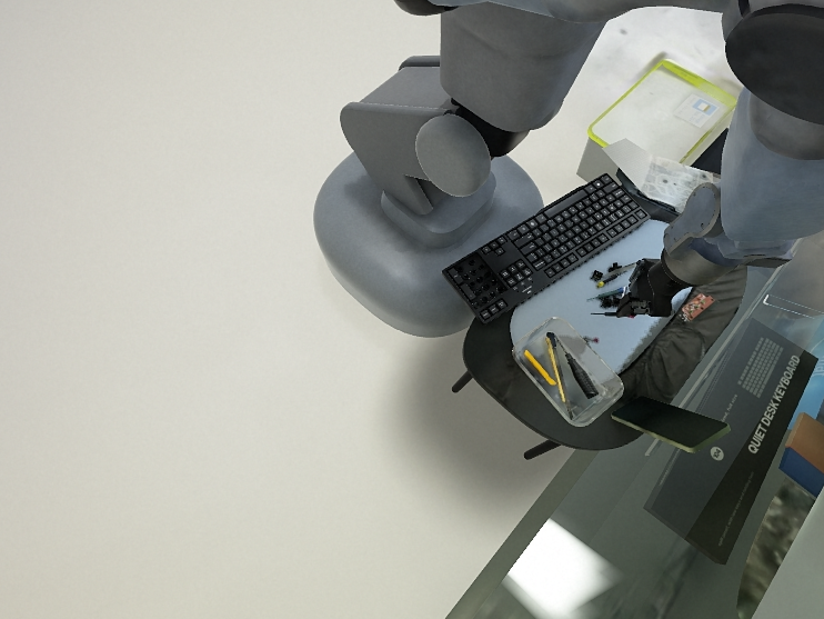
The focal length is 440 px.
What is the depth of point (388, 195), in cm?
103.1
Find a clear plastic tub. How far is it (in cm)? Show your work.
Pixel: (586, 413)
Endpoints: (533, 329), (603, 412)
Apparent span = sqrt((603 - 533)^2 + (412 - 329)^2) = 109 px
Actual span ≈ 17.3 cm
Distance = focal length * actual span / apparent span = 440 * 17.3 / 109 = 69.8 cm
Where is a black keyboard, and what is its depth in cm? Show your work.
Pixel: (484, 272)
Endpoints: (528, 218), (564, 274)
Apparent span = sqrt((564 - 528)^2 + (274 - 218)^2) = 67 px
Actual span ≈ 13.5 cm
Distance = focal length * actual span / apparent span = 440 * 13.5 / 67 = 88.7 cm
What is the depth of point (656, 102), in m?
1.356
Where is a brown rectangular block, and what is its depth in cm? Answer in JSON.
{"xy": [807, 445], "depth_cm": 77.1}
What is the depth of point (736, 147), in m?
0.314
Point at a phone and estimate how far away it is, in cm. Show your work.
Pixel: (662, 423)
Endpoints: (618, 407), (715, 440)
Apparent span = sqrt((715 - 618)^2 + (440 - 407)^2) = 102 px
Actual span ≈ 16.1 cm
Distance = focal length * actual span / apparent span = 440 * 16.1 / 102 = 69.5 cm
